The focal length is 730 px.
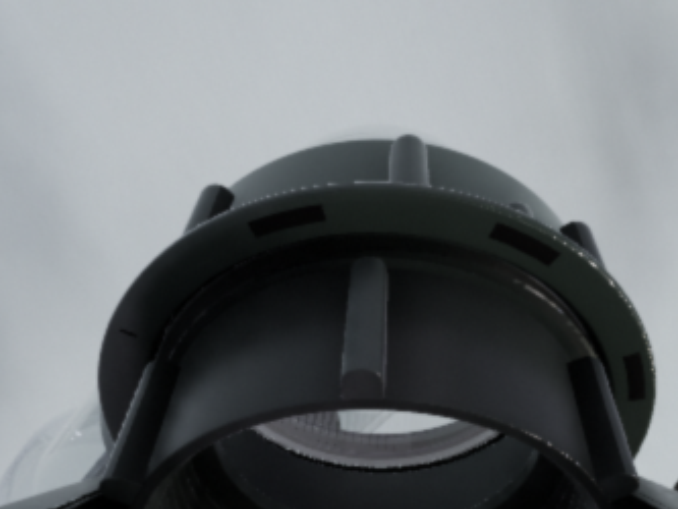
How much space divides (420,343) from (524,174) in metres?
0.284

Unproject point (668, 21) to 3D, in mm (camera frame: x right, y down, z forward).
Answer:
(182, -129, 391)

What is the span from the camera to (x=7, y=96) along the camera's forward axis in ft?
0.685

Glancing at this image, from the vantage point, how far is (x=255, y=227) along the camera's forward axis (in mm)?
75

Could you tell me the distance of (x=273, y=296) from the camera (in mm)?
76

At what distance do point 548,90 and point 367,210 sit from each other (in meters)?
0.292

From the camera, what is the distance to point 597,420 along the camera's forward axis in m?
0.070

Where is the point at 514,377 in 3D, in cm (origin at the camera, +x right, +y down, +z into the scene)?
(1.6, 1.2, 6.6)

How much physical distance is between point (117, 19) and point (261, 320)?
0.178 metres

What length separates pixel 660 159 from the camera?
0.401 metres

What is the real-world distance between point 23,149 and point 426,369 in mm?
181

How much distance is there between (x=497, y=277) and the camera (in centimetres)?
7.5

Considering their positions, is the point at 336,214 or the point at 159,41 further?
the point at 159,41

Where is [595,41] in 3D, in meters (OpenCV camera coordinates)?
(0.128, -0.106, 0.355)

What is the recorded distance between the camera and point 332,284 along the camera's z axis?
7.4 centimetres

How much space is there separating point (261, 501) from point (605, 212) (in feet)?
1.057

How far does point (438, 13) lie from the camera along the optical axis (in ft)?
0.966

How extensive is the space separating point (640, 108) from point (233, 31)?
0.242m

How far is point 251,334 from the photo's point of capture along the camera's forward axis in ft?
0.237
